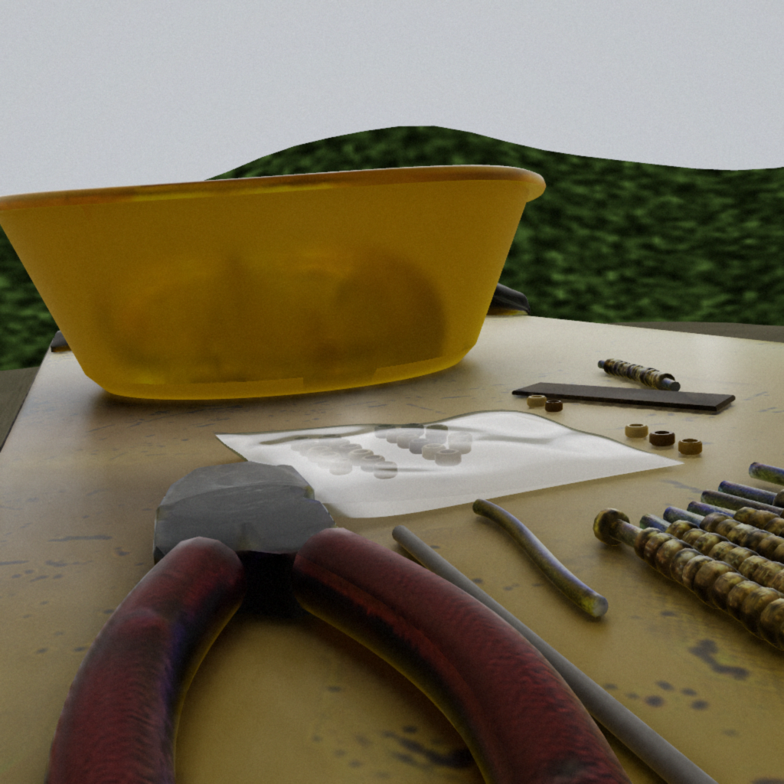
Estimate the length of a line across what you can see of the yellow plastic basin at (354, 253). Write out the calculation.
Physical size ≈ 20.0 cm
Opposite edges: (43, 300), (502, 270)
Size in the image = √((502 − 43)² + (300 − 270)²) = 460 px
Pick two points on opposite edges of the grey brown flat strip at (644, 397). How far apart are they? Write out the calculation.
Physical size ≈ 7.8 cm
Opposite edges: (517, 389), (729, 403)
Size in the image = √((729 − 517)² + (403 − 389)²) = 212 px
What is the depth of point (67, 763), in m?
0.083
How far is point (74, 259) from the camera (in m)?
0.348
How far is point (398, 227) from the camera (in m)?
0.341
